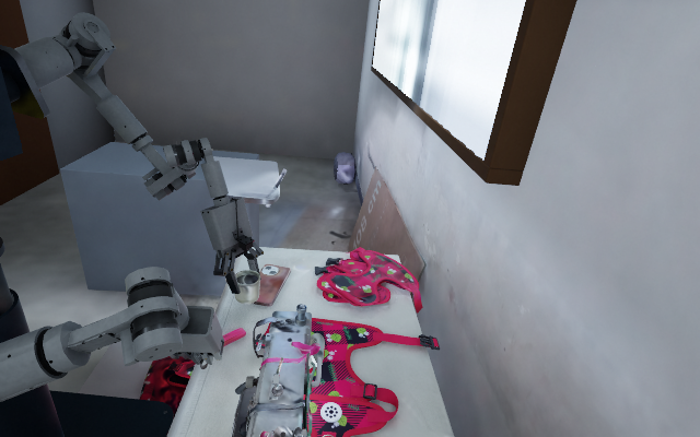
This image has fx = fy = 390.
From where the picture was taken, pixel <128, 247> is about 199 centimetres away.
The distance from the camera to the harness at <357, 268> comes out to 113 centimetres.
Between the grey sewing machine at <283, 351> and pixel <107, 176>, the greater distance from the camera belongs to pixel <107, 176>.
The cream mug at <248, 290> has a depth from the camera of 91 centimetres.
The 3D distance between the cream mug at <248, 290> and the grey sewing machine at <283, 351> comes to 38 centimetres.
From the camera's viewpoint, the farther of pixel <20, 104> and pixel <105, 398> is pixel <105, 398>.
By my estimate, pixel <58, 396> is 124 centimetres from the camera.
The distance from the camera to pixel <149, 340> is 39 centimetres.
